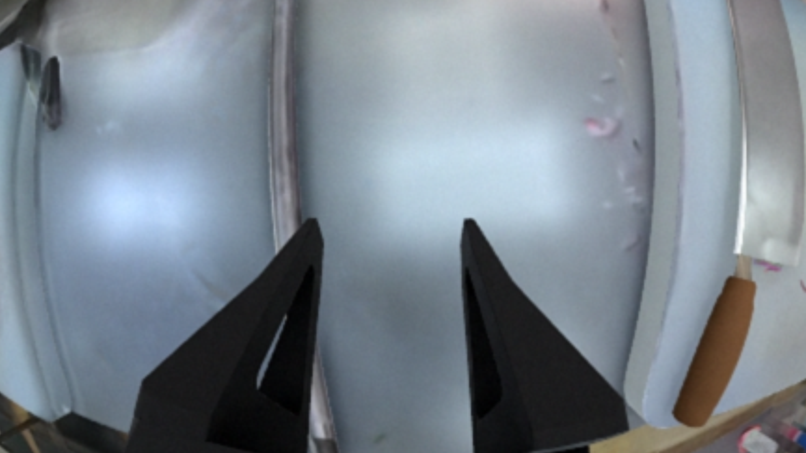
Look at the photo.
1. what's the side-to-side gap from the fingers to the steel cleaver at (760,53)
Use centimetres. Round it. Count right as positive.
+25
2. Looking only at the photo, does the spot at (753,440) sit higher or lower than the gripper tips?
lower
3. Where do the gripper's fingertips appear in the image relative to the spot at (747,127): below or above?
below
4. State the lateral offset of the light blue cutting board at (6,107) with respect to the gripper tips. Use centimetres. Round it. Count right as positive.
-34
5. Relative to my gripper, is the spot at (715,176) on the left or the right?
right
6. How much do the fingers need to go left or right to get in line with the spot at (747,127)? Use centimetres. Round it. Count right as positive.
+21
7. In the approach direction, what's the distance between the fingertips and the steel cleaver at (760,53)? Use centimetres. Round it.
10
